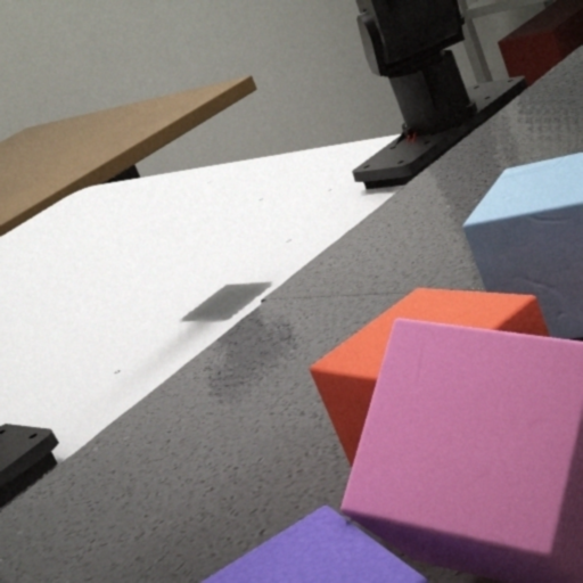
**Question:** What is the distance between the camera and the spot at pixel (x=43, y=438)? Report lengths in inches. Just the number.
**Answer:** 31

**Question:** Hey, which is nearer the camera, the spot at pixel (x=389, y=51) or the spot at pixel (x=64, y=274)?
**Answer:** spot at pixel (x=389, y=51)

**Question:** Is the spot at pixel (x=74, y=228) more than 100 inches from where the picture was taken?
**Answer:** No.

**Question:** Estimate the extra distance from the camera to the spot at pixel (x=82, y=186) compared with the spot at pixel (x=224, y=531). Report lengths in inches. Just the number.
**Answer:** 58

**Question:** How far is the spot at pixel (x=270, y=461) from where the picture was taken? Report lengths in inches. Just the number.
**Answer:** 18

